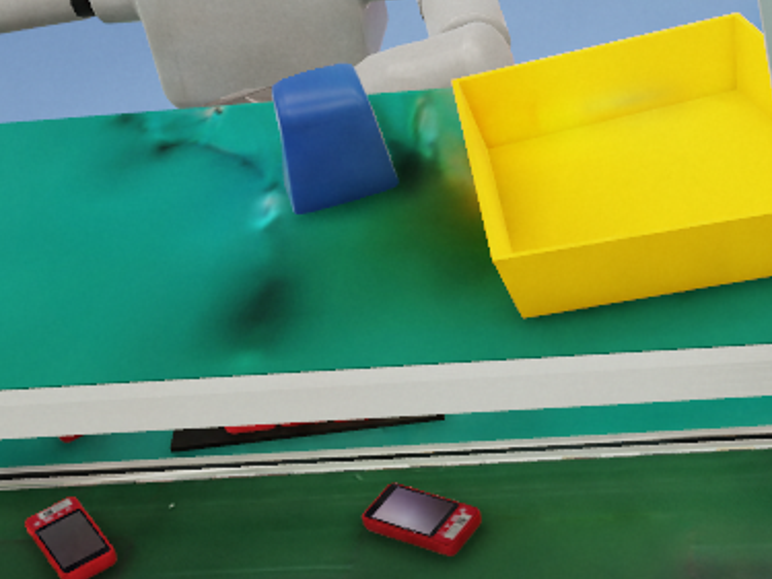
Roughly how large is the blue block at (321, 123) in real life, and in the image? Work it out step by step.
Physical size ≈ 12.6 cm
Opposite edges: (304, 72), (347, 201)
Apparent size = √((347 − 304)² + (201 − 72)²) = 136 px
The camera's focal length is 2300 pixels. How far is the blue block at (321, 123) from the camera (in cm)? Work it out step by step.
Depth = focal length × physical size ÷ apparent size = 2300 × 12.6 ÷ 136 = 213.1 cm
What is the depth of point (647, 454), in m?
2.52
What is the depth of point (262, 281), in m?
2.06
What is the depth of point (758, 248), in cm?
192.6
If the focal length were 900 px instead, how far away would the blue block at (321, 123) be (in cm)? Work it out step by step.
Depth = focal length × physical size ÷ apparent size = 900 × 12.6 ÷ 136 = 83.4 cm
